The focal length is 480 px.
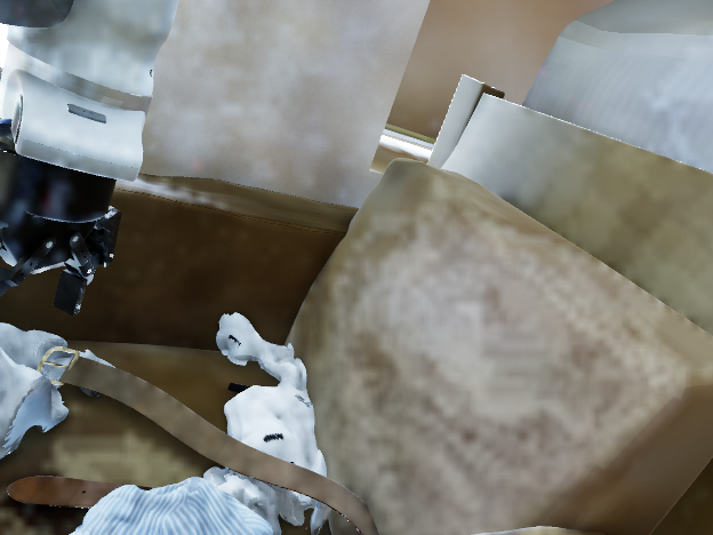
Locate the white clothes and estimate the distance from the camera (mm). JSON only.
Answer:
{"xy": [254, 408], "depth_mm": 671}

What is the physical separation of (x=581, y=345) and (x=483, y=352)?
4.00 inches

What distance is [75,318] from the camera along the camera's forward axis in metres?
0.751

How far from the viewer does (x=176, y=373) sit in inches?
29.24

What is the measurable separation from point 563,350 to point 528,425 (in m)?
0.079

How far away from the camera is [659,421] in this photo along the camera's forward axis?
1.253 feet

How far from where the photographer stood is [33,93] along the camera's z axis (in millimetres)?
280

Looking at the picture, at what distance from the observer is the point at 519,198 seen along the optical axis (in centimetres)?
75.8

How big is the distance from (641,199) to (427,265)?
10.50 inches

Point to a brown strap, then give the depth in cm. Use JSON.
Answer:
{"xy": [317, 488], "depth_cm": 55.7}

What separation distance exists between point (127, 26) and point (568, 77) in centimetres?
77.5

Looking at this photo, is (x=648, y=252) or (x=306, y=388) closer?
(x=648, y=252)

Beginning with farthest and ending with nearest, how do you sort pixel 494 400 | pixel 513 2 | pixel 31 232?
pixel 513 2 > pixel 494 400 > pixel 31 232

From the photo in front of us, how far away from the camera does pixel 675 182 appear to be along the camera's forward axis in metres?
0.531

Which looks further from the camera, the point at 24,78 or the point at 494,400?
the point at 494,400

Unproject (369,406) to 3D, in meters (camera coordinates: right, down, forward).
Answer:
(0.016, 0.173, 0.598)

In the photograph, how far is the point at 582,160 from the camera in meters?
0.661

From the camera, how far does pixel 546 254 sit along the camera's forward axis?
56.5cm

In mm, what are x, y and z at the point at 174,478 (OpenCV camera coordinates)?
(-220, 254, 580)
